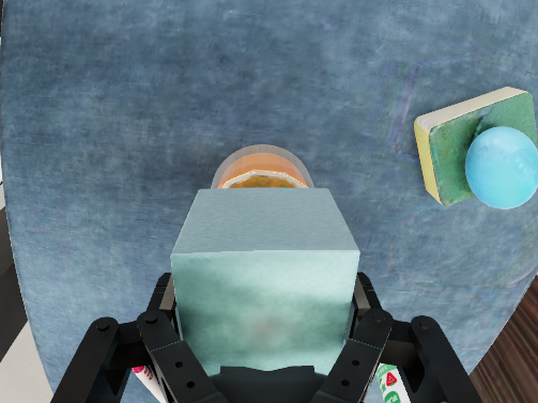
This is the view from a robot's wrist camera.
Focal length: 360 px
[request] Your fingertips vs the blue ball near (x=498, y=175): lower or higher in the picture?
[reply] lower
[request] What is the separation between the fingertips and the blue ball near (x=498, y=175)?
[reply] 17.0 cm
